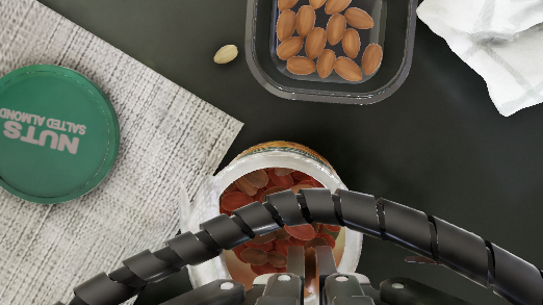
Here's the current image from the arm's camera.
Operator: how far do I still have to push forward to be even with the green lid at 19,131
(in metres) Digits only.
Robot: 0.071
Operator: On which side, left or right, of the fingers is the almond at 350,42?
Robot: right
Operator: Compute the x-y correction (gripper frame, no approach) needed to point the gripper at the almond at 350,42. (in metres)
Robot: right: 0.025 and up: 0.112
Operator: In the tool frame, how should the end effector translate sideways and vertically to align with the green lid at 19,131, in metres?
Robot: left: 0.176 and up: 0.058
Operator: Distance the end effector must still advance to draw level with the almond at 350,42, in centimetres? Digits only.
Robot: 7.3
